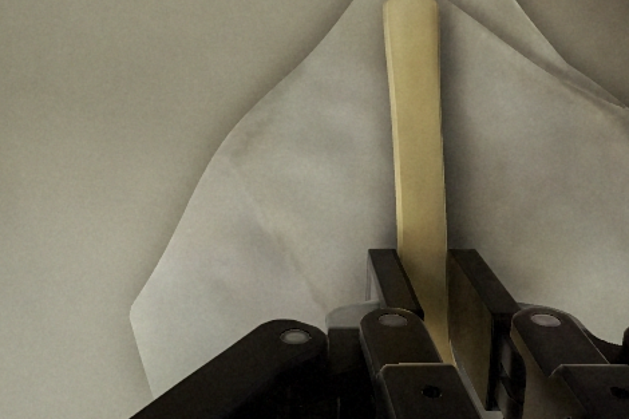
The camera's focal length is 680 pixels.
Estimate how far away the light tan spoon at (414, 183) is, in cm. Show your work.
Physical size ≈ 1.2 cm
Opposite edges: (394, 185), (444, 182)
Apparent size = √((444 − 394)² + (185 − 182)²) = 50 px
Distance = focal length × physical size ÷ apparent size = 680 × 1.2 ÷ 50 = 16.3 cm
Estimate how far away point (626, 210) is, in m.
0.178
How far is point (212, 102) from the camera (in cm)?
18.1
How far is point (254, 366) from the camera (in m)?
0.110
